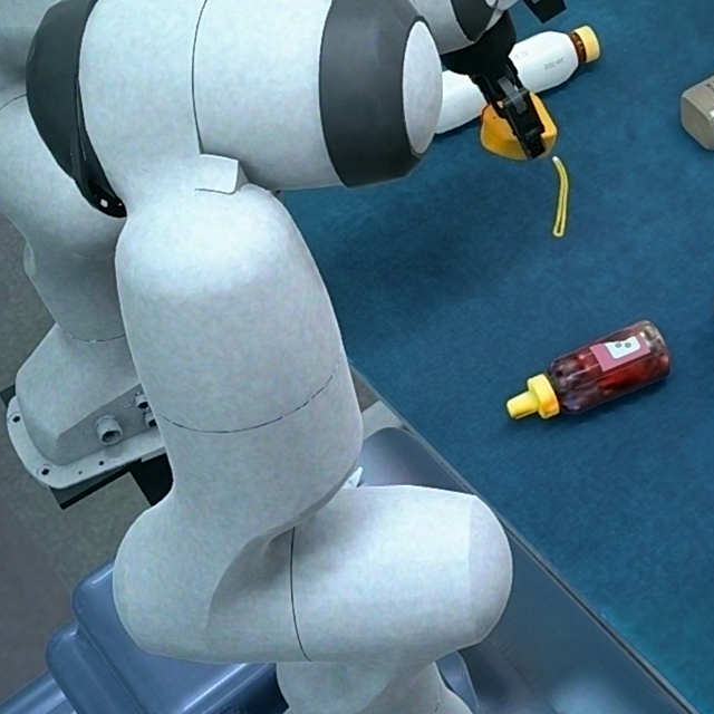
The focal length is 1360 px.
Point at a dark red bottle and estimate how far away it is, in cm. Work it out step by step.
Position in the image: (607, 373)
Edge pixels: (553, 392), (666, 343)
Apparent size = sqrt((666 - 553)^2 + (392 - 343)^2) = 123 px
Real size ≈ 11.8 cm
Distance = focal length * real size / apparent size = 1360 * 11.8 / 123 = 130.5 cm
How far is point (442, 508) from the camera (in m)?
0.847
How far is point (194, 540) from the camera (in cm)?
79.1
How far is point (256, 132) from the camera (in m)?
0.674
